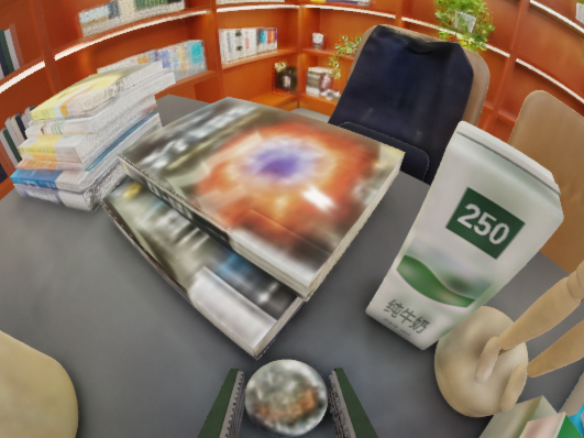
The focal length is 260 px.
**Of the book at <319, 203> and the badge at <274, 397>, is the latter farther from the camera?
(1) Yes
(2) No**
2

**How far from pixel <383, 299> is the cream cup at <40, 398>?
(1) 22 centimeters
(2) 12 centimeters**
1

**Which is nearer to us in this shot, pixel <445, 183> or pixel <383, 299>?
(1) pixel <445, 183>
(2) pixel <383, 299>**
1

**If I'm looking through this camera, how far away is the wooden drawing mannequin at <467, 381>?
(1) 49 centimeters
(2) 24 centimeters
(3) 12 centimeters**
3

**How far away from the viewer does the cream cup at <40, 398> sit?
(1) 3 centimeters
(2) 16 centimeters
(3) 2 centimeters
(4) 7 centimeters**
4

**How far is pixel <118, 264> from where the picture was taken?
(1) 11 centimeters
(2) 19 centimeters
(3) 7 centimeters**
2

